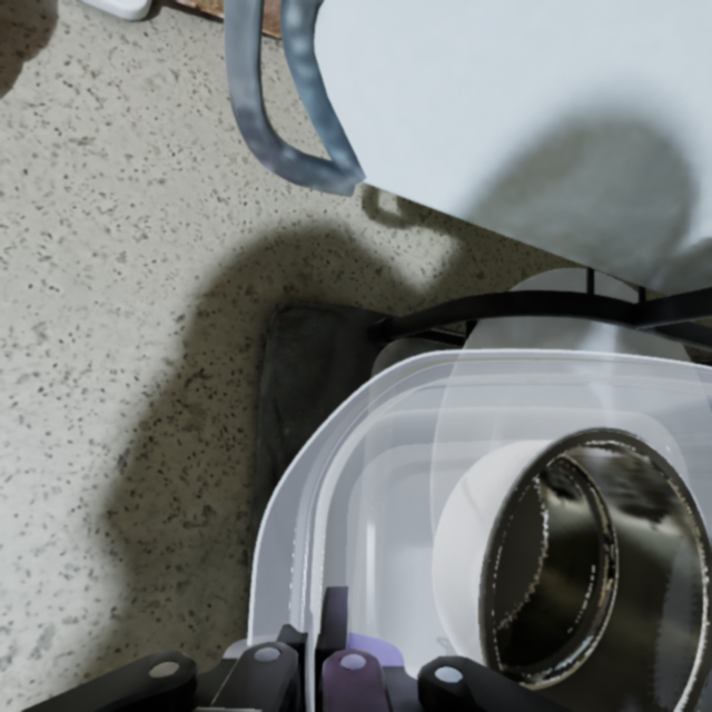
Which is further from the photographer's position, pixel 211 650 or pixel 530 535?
pixel 211 650

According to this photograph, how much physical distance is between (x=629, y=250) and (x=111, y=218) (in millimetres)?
277

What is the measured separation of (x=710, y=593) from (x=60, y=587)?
0.972ft

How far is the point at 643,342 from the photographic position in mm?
310

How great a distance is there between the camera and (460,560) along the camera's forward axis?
14.7 cm

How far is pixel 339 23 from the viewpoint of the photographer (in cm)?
11.6

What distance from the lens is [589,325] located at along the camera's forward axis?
286 mm

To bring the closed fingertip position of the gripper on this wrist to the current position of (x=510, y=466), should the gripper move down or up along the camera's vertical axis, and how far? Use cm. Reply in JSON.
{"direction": "up", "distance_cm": 3.9}

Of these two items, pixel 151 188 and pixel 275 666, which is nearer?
pixel 275 666

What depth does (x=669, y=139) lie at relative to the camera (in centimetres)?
15.7

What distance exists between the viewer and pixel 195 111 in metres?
0.286

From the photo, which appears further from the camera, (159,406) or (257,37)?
(159,406)

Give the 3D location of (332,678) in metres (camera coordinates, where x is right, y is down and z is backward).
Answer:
(-0.004, 0.060, -0.081)

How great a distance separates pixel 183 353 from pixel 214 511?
9.8 cm

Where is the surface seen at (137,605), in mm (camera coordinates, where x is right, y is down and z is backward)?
(-121, 138, -243)

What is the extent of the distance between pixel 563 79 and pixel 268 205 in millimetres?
207

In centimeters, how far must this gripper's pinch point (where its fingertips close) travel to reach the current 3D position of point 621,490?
13.7

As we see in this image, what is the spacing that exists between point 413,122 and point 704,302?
0.508ft

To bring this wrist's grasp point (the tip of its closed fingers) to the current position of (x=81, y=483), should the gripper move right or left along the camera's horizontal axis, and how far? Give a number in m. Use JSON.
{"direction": "left", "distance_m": 0.140}

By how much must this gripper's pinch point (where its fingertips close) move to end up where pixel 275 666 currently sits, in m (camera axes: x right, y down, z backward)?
(-0.006, -0.020, 0.046)

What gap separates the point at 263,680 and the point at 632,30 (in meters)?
0.187

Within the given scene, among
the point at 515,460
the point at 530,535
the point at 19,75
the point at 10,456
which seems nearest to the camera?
the point at 515,460

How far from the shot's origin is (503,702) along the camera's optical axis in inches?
2.88

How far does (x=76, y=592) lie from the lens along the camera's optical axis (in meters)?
0.232

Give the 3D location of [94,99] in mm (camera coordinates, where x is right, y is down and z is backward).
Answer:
(-156, -153, -261)

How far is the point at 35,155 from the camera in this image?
0.804 feet

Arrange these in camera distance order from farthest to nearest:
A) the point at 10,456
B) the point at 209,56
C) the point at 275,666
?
the point at 209,56, the point at 10,456, the point at 275,666
